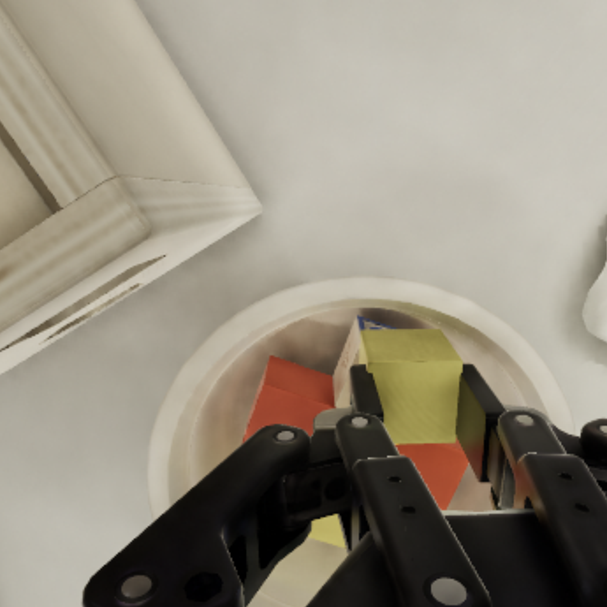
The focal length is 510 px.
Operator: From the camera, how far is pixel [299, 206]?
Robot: About 8.7 inches from the camera.
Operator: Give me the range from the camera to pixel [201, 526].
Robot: 3.6 inches or so.
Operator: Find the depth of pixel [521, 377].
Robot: That's 6.8 inches.
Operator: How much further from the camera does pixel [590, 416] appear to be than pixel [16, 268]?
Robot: It's 5.8 inches farther away.
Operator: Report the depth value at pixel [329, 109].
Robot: Roughly 8.4 inches from the viewpoint.
